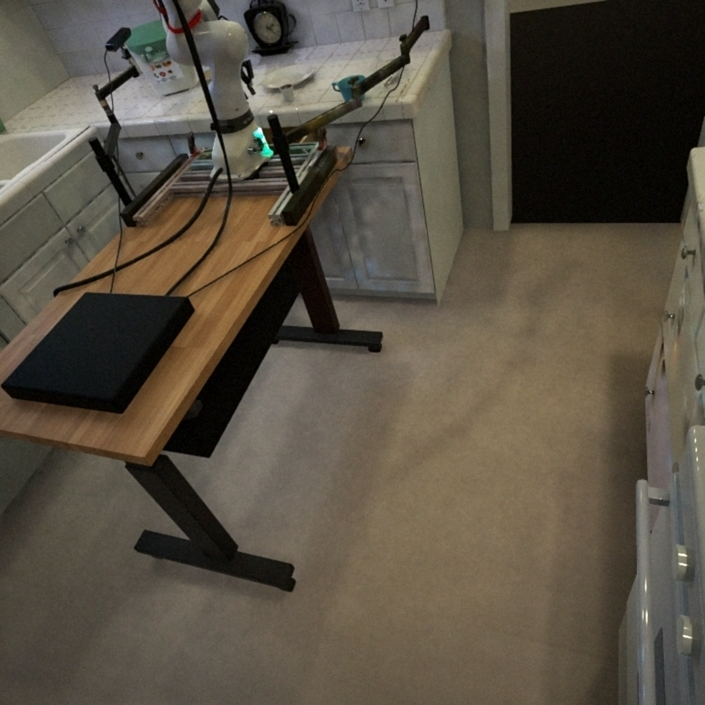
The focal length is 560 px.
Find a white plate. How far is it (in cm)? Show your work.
Location: (295, 78)
Edge pixels: (261, 83), (314, 70)
Size in the image = sqrt((314 - 261)^2 + (83 - 70)^2) = 55 px
Real size: about 21.0 cm
Depth = focal length * real size / size in the image = 560 * 21.0 / 55 = 213.8 cm
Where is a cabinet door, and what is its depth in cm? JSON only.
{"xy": [391, 206], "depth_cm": 212.8}
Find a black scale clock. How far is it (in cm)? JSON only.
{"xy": [274, 14], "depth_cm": 230.3}
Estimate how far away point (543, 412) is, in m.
1.973
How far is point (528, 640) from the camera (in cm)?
148.9
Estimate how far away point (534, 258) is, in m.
2.560
